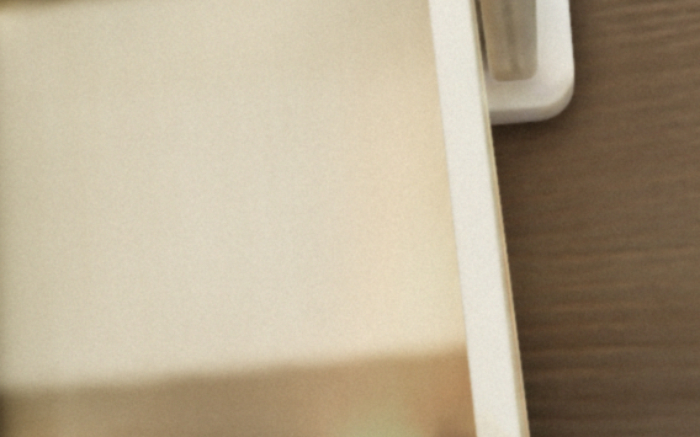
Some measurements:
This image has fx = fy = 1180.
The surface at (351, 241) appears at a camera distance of 23.6 cm.
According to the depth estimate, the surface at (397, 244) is 23.5 cm from the camera.
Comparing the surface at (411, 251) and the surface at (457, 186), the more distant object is the surface at (411, 251).
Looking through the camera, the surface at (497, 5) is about 21.1 cm away.
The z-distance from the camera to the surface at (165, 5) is 25.3 cm.
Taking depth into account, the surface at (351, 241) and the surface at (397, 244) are 0.9 cm apart.
